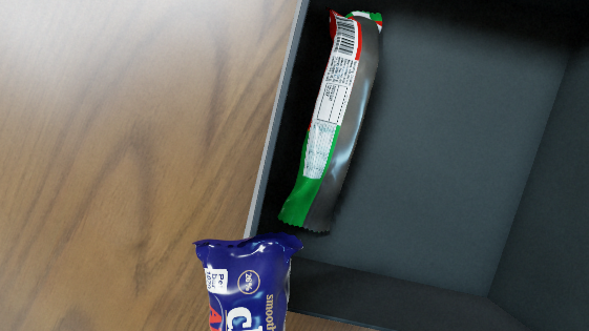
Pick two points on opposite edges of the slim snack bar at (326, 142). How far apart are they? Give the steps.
Actual size ~ 13.3 cm
Endpoints: (307, 228), (357, 10)
Size in the image = sqrt((357 - 307)**2 + (228 - 10)**2) = 224 px
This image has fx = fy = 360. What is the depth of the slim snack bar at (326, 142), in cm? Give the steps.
Depth = focal length * actual size / size in the image = 360 * 13.3 / 224 = 21.4 cm
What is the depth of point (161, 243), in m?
0.249
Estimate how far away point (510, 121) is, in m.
0.231
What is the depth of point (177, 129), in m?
0.237
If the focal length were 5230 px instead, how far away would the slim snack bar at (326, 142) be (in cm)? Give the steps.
Depth = focal length * actual size / size in the image = 5230 * 13.3 / 224 = 310.5 cm
